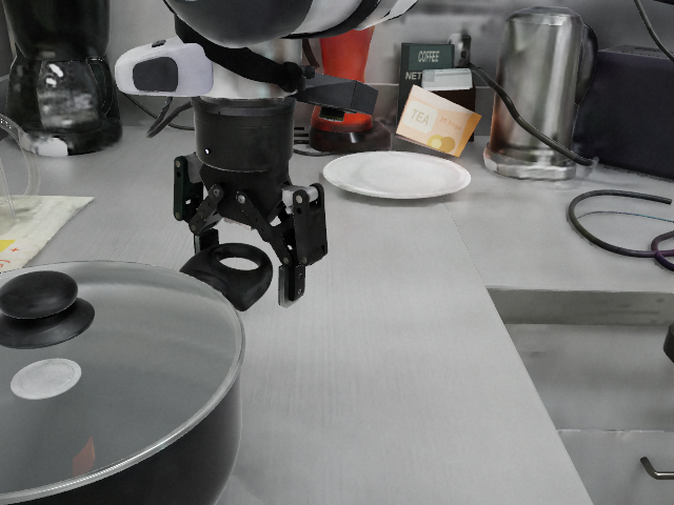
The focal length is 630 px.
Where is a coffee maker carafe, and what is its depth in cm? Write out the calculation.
Location: (67, 104)
Edges: (38, 98), (112, 93)
Size in the image = √((112 - 38)² + (98 - 93)²) = 74 px
Physical size ≈ 12.2 cm
Depth = focal length · physical size / size in the image = 630 · 12.2 / 74 = 103.9 cm
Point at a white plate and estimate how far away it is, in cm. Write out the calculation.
Location: (387, 181)
Edges: (323, 175), (470, 175)
Size in the image = 470 - 323 = 147 px
Physical size ≈ 23.5 cm
Depth = focal length · physical size / size in the image = 630 · 23.5 / 147 = 100.7 cm
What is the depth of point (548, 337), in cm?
78.8
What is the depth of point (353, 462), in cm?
46.7
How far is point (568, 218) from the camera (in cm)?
91.5
